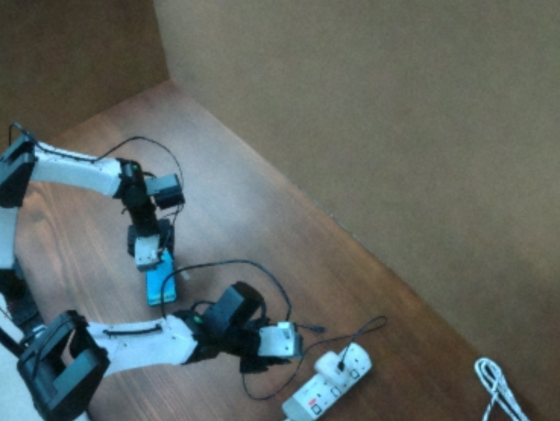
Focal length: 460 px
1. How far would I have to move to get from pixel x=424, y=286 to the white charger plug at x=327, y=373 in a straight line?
30.6 cm
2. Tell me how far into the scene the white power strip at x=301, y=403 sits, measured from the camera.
84.1 cm
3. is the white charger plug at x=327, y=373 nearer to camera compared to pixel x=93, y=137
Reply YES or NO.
YES
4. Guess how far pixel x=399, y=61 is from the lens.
71.4 cm
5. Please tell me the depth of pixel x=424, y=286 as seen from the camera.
98.2 cm
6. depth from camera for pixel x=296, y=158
116.2 cm
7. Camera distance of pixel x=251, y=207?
118.9 cm
